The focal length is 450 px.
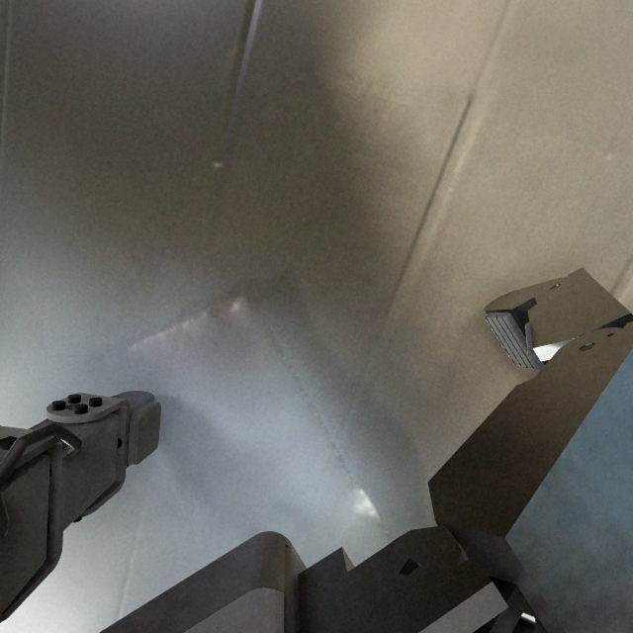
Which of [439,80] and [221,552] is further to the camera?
[221,552]

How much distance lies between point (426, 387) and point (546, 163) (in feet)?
0.304

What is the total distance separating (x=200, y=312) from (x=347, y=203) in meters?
0.070

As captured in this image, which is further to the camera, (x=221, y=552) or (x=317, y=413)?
(x=221, y=552)

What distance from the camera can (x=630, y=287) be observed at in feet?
0.550

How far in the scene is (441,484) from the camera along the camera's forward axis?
0.238 ft

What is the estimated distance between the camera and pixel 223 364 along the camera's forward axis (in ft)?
0.608

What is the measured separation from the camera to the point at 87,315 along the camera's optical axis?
7.08 inches

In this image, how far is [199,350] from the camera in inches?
7.22

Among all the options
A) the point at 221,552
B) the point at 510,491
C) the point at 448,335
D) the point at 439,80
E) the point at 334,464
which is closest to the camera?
the point at 510,491

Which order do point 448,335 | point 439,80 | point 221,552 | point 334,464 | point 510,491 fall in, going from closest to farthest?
point 510,491
point 439,80
point 448,335
point 334,464
point 221,552

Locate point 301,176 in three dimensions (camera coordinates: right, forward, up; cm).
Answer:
(-0.5, 15.9, 4.9)

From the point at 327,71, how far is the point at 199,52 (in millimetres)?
42

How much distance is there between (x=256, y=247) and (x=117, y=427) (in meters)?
0.078

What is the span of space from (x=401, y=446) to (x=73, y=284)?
0.487 ft

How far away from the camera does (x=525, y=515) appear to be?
0.185 ft

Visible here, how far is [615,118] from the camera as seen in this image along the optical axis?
5.85 inches

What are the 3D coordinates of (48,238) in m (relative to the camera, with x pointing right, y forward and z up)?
(-0.100, 0.170, 0.029)

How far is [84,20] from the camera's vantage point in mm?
145

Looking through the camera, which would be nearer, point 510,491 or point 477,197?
point 510,491

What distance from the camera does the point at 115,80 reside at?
150mm

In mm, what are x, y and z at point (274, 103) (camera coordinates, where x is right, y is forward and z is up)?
(-14, 151, 71)

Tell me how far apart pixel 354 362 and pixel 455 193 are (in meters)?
0.074
